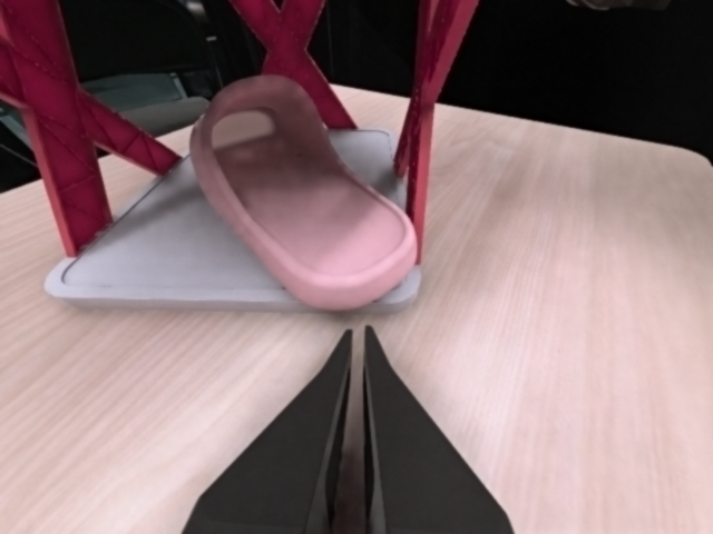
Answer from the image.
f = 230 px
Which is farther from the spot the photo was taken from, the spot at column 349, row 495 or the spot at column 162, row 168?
The spot at column 162, row 168.
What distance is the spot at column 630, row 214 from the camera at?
20.4 centimeters.
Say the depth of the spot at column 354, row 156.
25.3 centimeters.
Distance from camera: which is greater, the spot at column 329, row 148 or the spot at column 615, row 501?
The spot at column 329, row 148.
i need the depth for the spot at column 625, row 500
9.2 centimeters.
